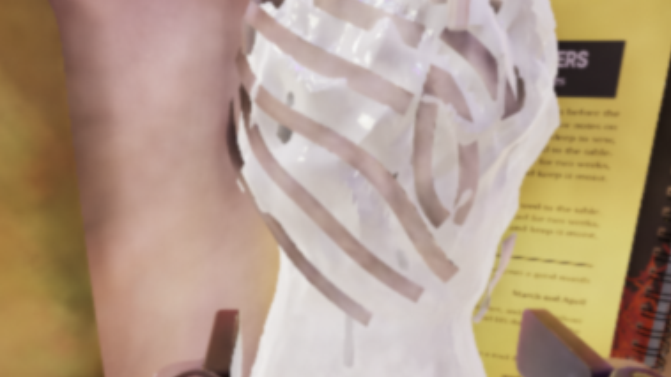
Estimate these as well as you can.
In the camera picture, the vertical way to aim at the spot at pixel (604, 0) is up.
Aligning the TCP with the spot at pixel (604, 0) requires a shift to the right.
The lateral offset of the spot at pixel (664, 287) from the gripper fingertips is 13 centimeters right.
